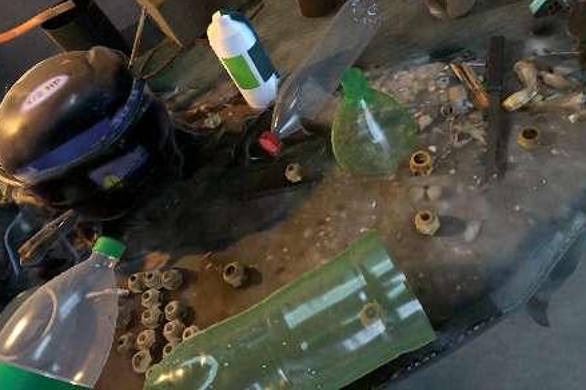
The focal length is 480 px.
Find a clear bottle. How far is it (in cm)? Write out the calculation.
Pixel: (56, 357)
Edge pixels: (17, 310), (105, 361)
Span in pixels = sqrt((105 - 17)**2 + (361 - 310)**2) = 102 px
Real span ~ 9.8 cm
Depth = focal length * real span / span in pixels = 480 * 9.8 / 102 = 46.1 cm
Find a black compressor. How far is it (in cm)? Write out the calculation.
Pixel: (64, 171)
Edge pixels: (39, 200), (83, 50)
Span in pixels = sqrt((83 - 39)**2 + (200 - 50)**2) = 156 px
Real span ~ 17.9 cm
Depth = focal length * real span / span in pixels = 480 * 17.9 / 156 = 55.1 cm
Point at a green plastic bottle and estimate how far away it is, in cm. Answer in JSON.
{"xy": [354, 315], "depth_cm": 38.0}
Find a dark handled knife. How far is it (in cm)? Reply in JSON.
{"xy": [493, 64], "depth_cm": 61.8}
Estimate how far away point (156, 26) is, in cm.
92.2
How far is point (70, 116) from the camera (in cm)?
50.9
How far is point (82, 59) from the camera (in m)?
0.554
